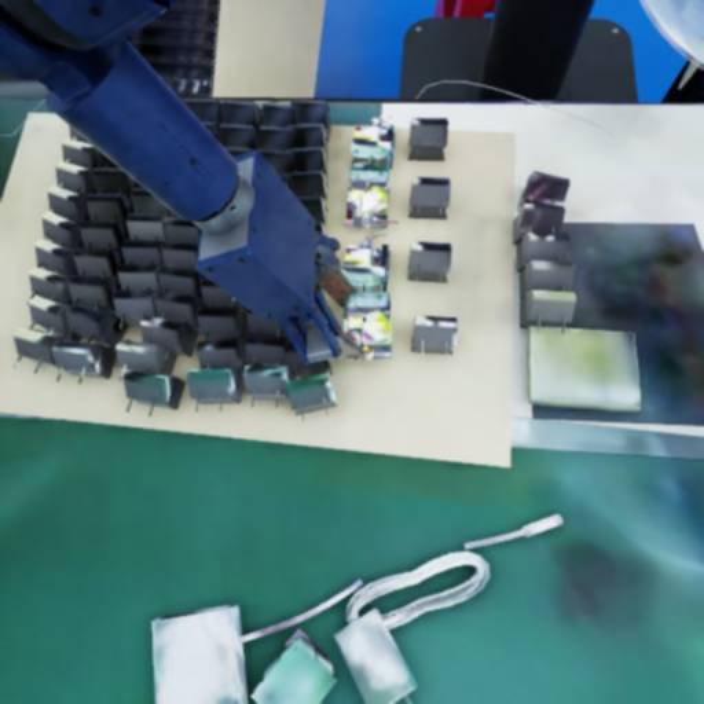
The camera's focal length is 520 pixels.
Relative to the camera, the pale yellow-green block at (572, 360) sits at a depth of 19.2 in.
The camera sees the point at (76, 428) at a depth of 20.7 in.
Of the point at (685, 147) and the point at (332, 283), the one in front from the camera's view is the point at (332, 283).
